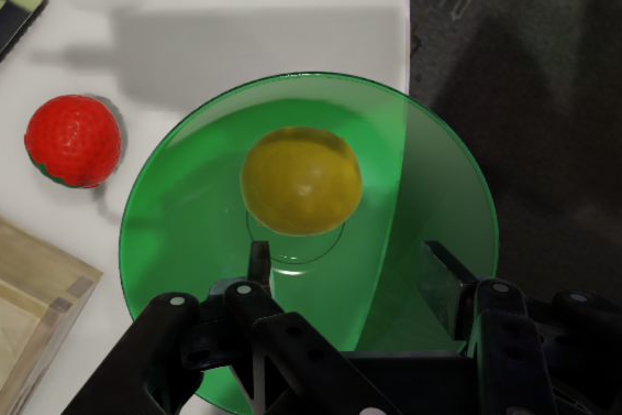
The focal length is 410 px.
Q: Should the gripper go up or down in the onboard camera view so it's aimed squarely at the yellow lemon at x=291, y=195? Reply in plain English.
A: Camera frame says up.
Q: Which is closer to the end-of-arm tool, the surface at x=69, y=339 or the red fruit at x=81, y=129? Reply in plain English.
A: The answer is the red fruit at x=81, y=129.
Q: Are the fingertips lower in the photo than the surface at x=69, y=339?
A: No.
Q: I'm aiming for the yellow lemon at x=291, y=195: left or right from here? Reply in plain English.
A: Left, no doubt.
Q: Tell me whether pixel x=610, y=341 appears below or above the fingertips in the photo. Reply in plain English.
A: In the photo, pixel x=610, y=341 is below the fingertips.
